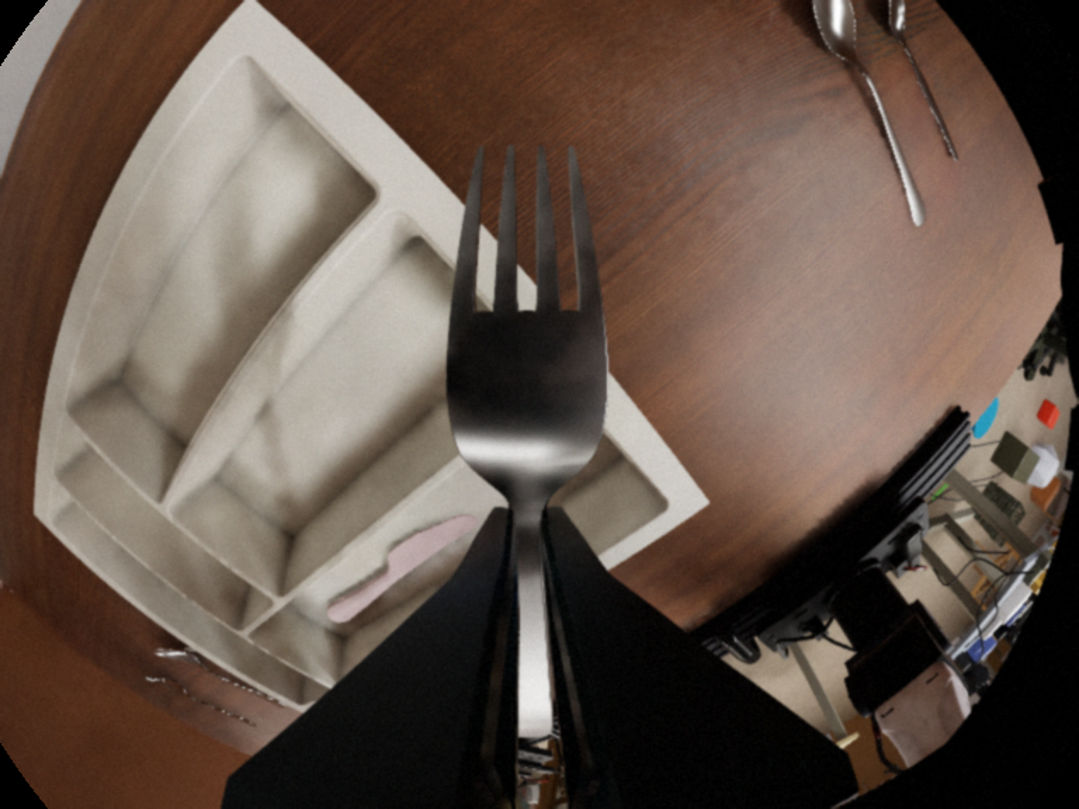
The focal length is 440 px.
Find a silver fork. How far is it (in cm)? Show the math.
Pixel: (510, 412)
Edge pixels: (453, 441), (600, 441)
Size in pixels = 600 - 453 = 147 px
Physical size: about 2.6 cm
Distance = focal length * physical size / size in pixels = 440 * 2.6 / 147 = 7.8 cm
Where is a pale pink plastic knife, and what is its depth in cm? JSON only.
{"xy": [454, 528], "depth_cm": 27.7}
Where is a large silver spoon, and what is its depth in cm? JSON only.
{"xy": [826, 16], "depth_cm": 14.3}
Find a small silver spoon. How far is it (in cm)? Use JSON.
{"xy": [930, 104], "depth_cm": 16.7}
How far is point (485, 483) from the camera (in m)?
0.266
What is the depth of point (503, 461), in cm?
7.8
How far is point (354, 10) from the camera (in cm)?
13.9
